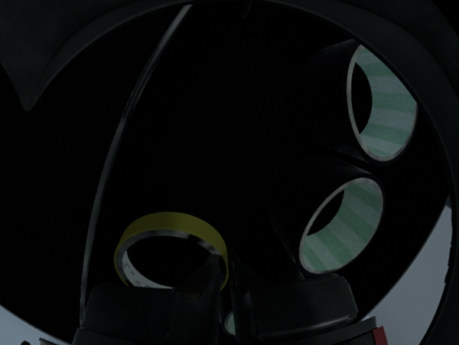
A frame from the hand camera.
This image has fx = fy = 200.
**Question:** Please say distance from gripper finger tip until the black tape roll near column 333, row 64. (Unit: cm) Roughly is fine.
**Answer:** 14

